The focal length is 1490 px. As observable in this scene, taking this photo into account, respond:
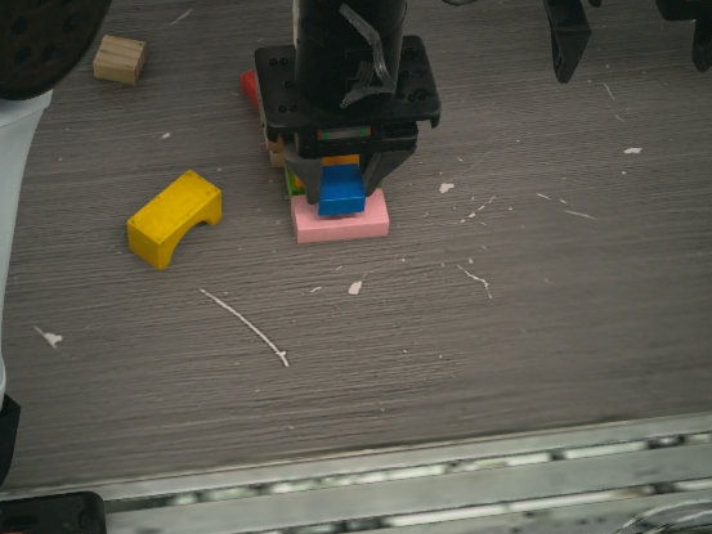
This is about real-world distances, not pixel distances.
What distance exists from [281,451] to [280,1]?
1.252 ft

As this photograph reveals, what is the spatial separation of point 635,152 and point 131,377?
38.3cm

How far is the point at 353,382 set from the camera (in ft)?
2.947

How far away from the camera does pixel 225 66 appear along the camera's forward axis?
1054 mm

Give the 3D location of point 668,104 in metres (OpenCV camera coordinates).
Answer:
(0.222, -0.115, 1.058)

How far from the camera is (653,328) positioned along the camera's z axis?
937mm

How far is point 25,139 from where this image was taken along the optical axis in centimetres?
60.3

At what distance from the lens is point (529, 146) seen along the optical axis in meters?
1.025

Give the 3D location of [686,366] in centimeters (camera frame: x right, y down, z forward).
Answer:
(20.5, 6.1, 92.1)

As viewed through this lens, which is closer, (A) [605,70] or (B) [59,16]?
(B) [59,16]

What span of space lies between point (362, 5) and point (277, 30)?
0.308 meters

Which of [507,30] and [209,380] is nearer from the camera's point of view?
[209,380]

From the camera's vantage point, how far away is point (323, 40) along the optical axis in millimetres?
802

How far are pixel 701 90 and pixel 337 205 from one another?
0.305 meters

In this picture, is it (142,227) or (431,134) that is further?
(431,134)

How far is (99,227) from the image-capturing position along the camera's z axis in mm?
959

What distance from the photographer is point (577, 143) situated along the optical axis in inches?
40.53
